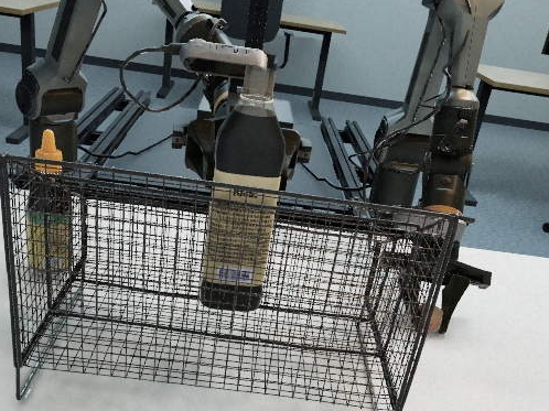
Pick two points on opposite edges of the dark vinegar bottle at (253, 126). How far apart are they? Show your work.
True size ~ 5.2 cm
Edge pixels: (223, 122), (281, 130)
Apparent size = sqrt((281 - 223)**2 + (130 - 122)**2) = 59 px
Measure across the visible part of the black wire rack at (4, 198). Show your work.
True size ~ 36.5 cm
Edge pixels: (7, 275), (429, 327)
Apparent size = sqrt((429 - 7)**2 + (327 - 275)**2) = 425 px
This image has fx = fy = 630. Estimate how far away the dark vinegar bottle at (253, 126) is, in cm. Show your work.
Depth = focal length * true size / apparent size = 630 * 5.2 / 59 = 55.5 cm
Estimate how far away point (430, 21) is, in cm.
92.4
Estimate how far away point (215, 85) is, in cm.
75.8
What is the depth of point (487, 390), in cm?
70.8
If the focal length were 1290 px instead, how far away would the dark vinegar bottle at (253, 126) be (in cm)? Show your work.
Depth = focal length * true size / apparent size = 1290 * 5.2 / 59 = 113.7 cm
